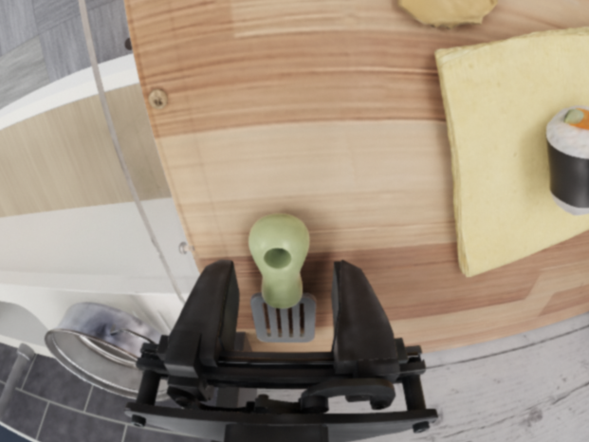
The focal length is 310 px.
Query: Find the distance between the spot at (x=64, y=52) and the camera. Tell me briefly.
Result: Looks like 556 mm.
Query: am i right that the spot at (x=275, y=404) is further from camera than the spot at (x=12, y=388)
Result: no
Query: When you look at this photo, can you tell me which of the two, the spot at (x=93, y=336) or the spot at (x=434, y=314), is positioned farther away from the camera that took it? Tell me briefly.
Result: The more distant is the spot at (x=434, y=314).
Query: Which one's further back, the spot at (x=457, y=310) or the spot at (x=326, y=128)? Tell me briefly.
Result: The spot at (x=457, y=310) lies farther out.
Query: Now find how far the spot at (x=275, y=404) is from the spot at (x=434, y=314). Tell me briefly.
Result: My estimate is 129 mm.
